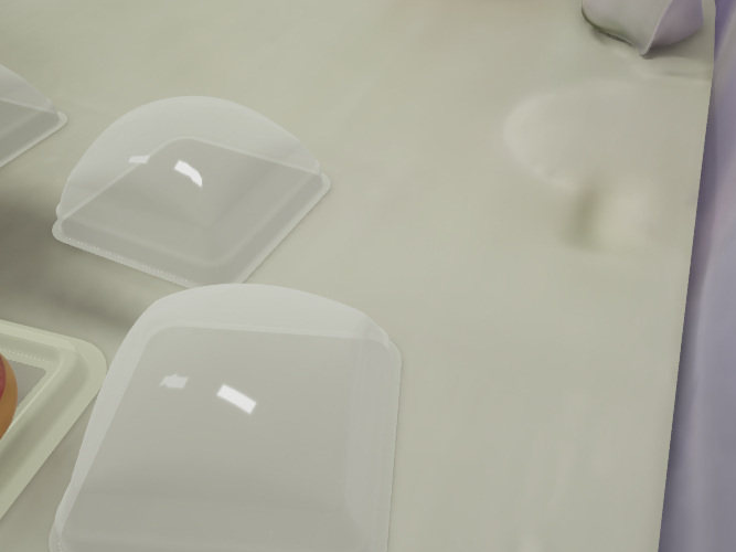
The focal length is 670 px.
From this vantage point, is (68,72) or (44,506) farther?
(68,72)

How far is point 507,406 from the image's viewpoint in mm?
168

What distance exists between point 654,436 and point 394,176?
12.9cm

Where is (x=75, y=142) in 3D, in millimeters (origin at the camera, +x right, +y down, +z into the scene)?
(-113, -51, 262)

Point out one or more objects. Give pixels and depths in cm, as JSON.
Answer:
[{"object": "clear lid", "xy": [198, 460], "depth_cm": 12.6}]

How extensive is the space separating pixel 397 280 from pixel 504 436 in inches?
2.43

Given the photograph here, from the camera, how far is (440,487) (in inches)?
5.97

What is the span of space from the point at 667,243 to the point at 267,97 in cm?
17.3

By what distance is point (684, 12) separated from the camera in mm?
330

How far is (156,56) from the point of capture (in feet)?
1.05

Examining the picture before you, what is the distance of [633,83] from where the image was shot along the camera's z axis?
304 millimetres

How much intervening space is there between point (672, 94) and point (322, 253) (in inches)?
7.37

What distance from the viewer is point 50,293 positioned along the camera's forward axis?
20.0 centimetres

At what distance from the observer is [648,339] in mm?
186

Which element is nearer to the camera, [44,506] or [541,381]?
[44,506]

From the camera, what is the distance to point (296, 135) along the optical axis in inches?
10.54

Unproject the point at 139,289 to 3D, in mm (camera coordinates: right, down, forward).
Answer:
(-68, 4, 201)

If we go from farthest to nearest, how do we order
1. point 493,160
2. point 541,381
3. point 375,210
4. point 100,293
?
point 493,160 → point 375,210 → point 100,293 → point 541,381
